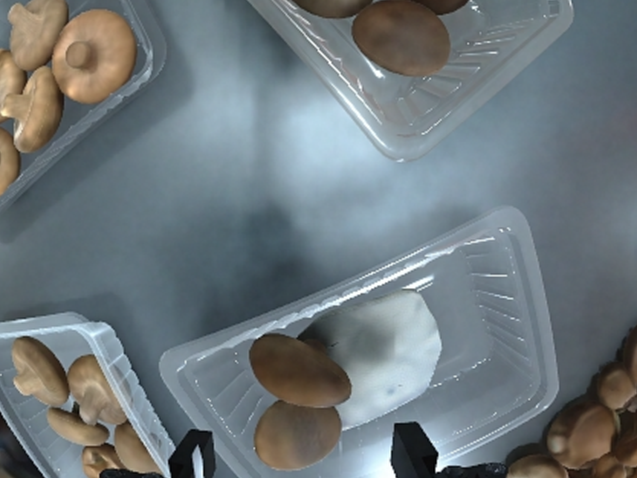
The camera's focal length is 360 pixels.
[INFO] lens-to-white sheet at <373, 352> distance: 173 millimetres
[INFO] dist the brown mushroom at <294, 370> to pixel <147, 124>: 132 millimetres
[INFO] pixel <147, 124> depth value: 157 millimetres
